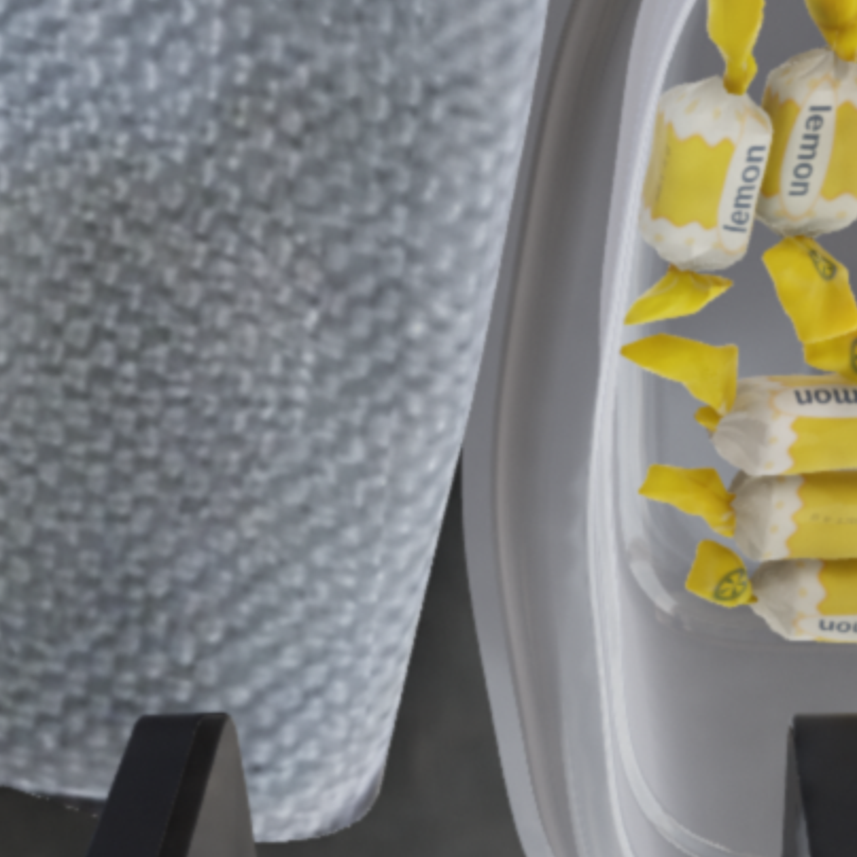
> Does aligning the hand with the sweet at (741, 427) involve moving right?
Yep.
> For the gripper to line up with pixel (64, 172), what vertical move in the end effector's frame is needed (mm)?
Up by 16 millimeters.
> How far in front of the end effector tip, along its axis, is the sweet at (741, 427) (mm)?
96 millimeters.
> hmm, pixel (387, 660)... left of my hand or right?
Left.
> how far in front of the tool tip is pixel (387, 660), along the approach
Give it in mm.
80 millimeters.
> If the end effector travels 130 millimeters straight along where it's pointed, does it stop short of pixel (64, 172)?
Nope.
